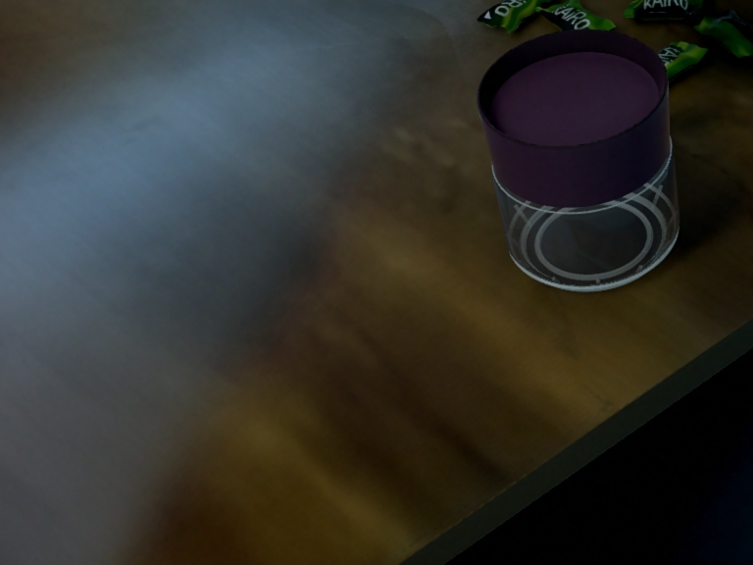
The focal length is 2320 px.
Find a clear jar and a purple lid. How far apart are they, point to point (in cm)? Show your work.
Clear jar: at (594, 237), depth ~ 113.5 cm
Purple lid: at (544, 128), depth ~ 112.9 cm
Gap in the image plane ~ 5.9 cm
Depth gap = 113.5 - 112.9 = 0.6 cm
Straight-line distance = sqrt(gap in the image plane**2 + depth gap**2) = sqrt(5.9**2 + 0.6**2) = 5.9 cm
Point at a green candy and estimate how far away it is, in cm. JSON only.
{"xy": [747, 42], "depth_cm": 128.5}
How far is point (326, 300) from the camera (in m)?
1.200
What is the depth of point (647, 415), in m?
1.122
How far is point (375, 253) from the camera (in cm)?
122.0
